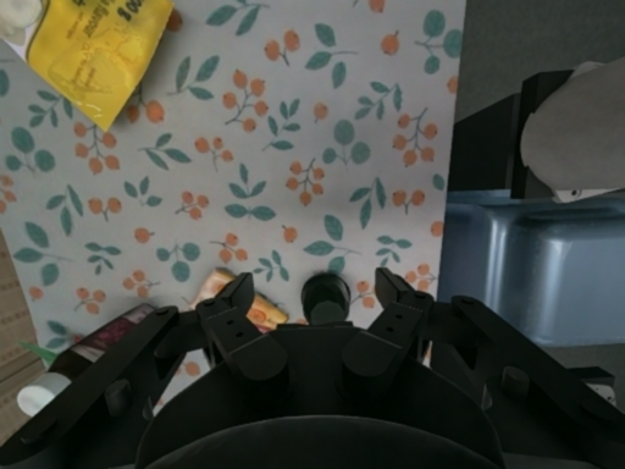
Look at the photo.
depth of the black container at <322, 298>
In meters, please.
0.290 m

I'm wondering how far the black container at <322, 298> is from the point at <606, 340>. In meters, please.
0.493 m

Distance, the point at <557, 198> to the point at <172, 283> in meters?
0.627 m

